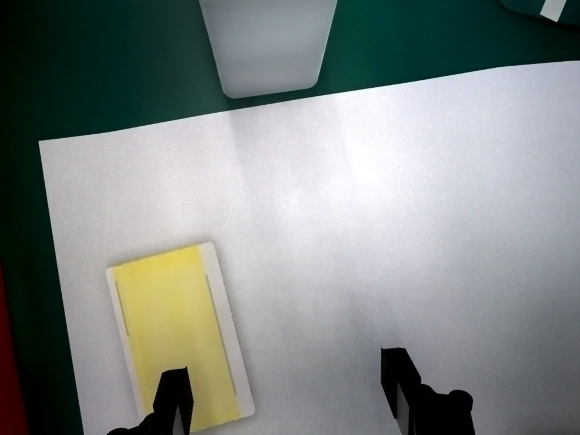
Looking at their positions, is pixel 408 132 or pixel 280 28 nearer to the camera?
pixel 280 28

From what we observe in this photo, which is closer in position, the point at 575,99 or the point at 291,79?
the point at 291,79

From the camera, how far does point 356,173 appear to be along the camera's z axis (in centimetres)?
23.4

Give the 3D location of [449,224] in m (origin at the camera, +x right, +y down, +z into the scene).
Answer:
(0.080, 0.003, 0.234)

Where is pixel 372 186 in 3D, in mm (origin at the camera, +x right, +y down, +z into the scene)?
(42, -15, 234)

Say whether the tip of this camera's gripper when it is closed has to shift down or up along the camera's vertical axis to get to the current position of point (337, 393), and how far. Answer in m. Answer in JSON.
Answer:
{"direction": "down", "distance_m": 0.028}

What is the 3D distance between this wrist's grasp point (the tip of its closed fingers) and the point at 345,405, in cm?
6.6

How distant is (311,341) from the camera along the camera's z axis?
22.6 centimetres

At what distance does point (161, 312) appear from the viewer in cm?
22.0

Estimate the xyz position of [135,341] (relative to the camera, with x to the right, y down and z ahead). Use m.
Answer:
(-0.073, 0.058, 0.219)

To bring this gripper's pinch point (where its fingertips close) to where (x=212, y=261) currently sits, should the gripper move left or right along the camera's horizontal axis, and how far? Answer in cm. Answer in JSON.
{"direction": "left", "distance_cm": 3.6}

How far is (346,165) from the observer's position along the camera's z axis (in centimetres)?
23.4

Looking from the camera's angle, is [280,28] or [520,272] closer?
[280,28]

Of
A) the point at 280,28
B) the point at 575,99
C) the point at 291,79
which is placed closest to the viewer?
the point at 280,28

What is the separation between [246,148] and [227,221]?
38mm

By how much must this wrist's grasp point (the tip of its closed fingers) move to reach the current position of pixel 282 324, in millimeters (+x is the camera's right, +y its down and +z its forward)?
(-2, -5, 52)

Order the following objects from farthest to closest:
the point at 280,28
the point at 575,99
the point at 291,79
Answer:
1. the point at 575,99
2. the point at 291,79
3. the point at 280,28

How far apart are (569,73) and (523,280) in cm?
11.1

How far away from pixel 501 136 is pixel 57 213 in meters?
0.226

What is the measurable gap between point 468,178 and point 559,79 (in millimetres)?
73

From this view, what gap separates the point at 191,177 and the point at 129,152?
0.033m

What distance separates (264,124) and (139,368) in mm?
132

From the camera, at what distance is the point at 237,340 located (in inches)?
8.73

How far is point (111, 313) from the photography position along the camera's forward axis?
22.4cm

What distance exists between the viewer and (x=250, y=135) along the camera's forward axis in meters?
0.234

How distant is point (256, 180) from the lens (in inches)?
9.14

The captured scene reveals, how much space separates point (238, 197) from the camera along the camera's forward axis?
0.231m
